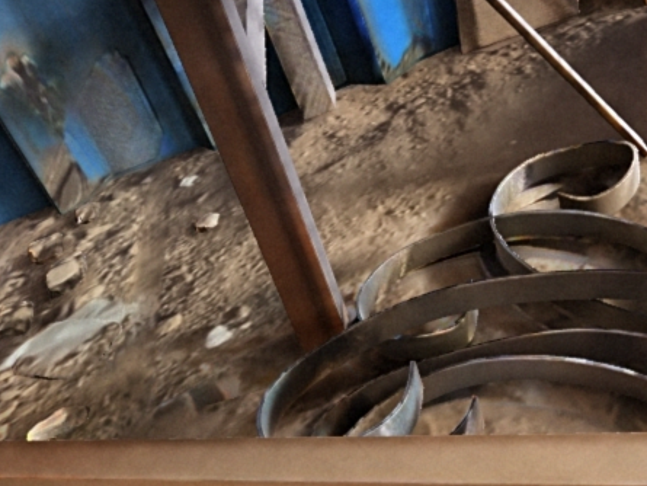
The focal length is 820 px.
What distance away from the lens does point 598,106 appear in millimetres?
661

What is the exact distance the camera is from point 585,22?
906 mm

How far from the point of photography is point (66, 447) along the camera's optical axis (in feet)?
1.36

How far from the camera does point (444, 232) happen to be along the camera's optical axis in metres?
0.67

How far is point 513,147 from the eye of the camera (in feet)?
2.54

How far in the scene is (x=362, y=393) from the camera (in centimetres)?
55.2

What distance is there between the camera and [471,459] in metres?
0.31

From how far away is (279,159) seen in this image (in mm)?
562

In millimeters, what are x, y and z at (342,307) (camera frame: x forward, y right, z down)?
(648, 16, 53)

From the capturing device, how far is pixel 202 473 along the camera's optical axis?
0.36m
